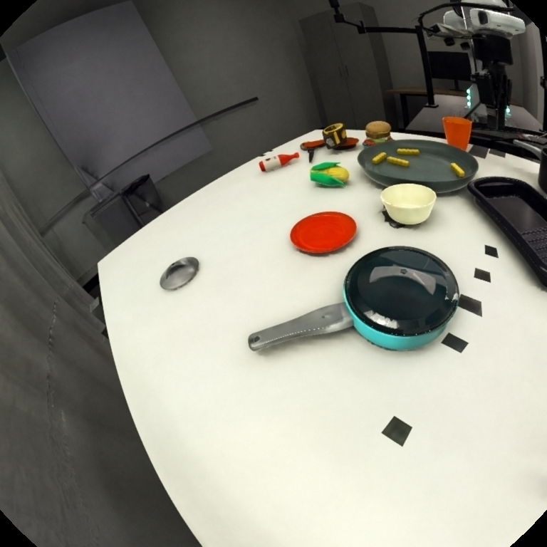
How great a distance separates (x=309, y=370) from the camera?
21.2cm

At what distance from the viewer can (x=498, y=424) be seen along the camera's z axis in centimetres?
11.2

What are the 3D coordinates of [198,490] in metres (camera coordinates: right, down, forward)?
(-0.064, 0.185, 0.148)

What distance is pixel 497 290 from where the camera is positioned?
193 mm

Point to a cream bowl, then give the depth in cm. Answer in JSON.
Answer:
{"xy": [402, 199], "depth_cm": 33.6}

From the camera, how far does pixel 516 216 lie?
0.247 metres

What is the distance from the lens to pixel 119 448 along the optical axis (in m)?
0.649

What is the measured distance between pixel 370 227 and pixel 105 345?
1.552 m

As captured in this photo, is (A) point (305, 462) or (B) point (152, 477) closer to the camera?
(A) point (305, 462)

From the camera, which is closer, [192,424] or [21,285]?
[192,424]

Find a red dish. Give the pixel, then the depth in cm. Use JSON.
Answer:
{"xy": [328, 234], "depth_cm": 33.9}

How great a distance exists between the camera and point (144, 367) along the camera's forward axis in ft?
0.873

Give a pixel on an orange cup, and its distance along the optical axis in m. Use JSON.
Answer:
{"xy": [462, 126], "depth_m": 0.388}

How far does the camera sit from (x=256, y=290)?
0.308 meters

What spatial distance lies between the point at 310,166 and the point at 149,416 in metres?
0.594

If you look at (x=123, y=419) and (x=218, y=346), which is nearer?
(x=218, y=346)

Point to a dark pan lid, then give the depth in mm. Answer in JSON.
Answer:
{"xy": [411, 303], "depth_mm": 187}

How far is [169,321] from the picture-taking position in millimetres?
314

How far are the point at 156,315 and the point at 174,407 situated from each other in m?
0.154

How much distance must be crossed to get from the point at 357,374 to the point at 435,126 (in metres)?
0.870

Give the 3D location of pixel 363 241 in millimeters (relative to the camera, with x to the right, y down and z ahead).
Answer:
(120, -42, 315)

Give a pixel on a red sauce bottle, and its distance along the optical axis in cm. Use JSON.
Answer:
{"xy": [272, 164], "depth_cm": 60.9}
